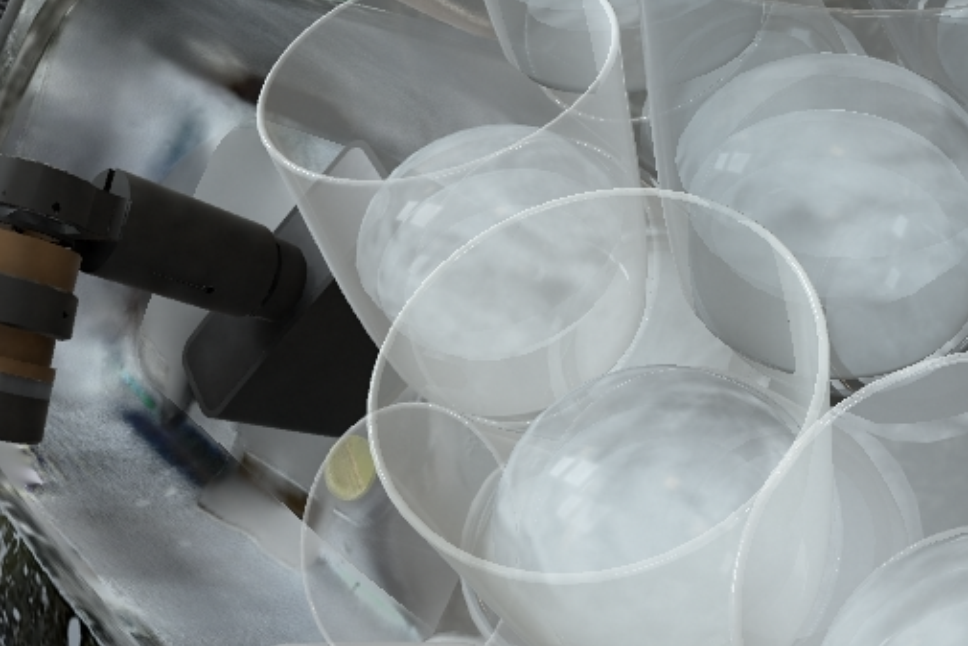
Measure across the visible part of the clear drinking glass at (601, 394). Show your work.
Real size ≈ 8.8 cm
Opposite edges: (518, 636), (672, 189)
Size in pixels = √((672 − 518)² + (636 − 189)²) = 473 px
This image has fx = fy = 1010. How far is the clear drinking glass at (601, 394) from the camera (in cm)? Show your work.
Depth = focal length × real size / size in pixels = 1010 × 8.8 / 473 = 18.8 cm
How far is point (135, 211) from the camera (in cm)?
34.1
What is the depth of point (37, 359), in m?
0.31
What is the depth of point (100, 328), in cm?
79.1
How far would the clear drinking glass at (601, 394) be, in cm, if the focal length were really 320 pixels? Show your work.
Depth = focal length × real size / size in pixels = 320 × 8.8 / 473 = 6.0 cm
